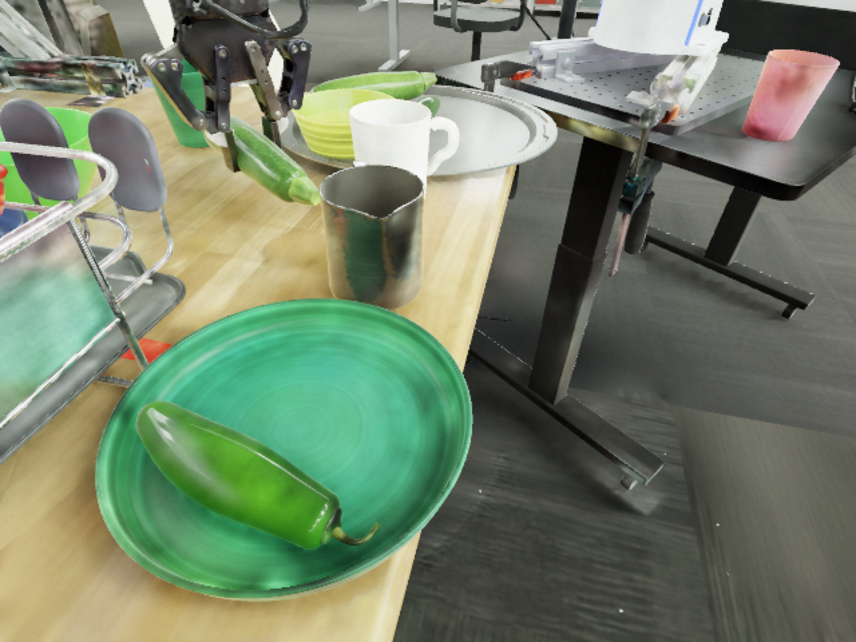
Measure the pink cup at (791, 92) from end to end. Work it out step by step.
Real span ≈ 11.1 cm
Endpoints: (774, 141), (806, 51)
Span in the image = √((806 - 774)² + (141 - 51)²) = 96 px
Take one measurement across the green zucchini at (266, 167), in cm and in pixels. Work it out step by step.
Real span ≈ 3.8 cm
Endpoints: (255, 182), (281, 149)
Span in the image = √((281 - 255)² + (182 - 149)²) = 42 px
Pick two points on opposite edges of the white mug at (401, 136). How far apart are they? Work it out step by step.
Real span ≈ 10.3 cm
Endpoints: (349, 116), (450, 156)
Span in the image = √((450 - 349)² + (156 - 116)²) = 109 px
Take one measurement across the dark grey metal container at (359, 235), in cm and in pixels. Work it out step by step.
Real span ≈ 6.5 cm
Endpoints: (325, 235), (423, 236)
Span in the image = √((423 - 325)² + (236 - 235)²) = 98 px
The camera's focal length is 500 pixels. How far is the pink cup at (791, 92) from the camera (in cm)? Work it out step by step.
Depth = focal length · real span / span in the image = 500 · 11.1 / 96 = 57.8 cm
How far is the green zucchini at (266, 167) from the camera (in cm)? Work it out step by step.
Depth = focal length · real span / span in the image = 500 · 3.8 / 42 = 45.2 cm
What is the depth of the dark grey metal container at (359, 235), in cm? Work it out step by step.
Depth = focal length · real span / span in the image = 500 · 6.5 / 98 = 33.2 cm
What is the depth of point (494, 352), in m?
1.302
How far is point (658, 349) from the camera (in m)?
1.442
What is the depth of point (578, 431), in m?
1.118
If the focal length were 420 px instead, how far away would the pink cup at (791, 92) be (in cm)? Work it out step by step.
Depth = focal length · real span / span in the image = 420 · 11.1 / 96 = 48.6 cm
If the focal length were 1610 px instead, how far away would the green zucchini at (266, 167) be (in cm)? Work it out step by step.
Depth = focal length · real span / span in the image = 1610 · 3.8 / 42 = 145.7 cm
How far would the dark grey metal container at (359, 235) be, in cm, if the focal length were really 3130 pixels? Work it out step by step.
Depth = focal length · real span / span in the image = 3130 · 6.5 / 98 = 207.6 cm
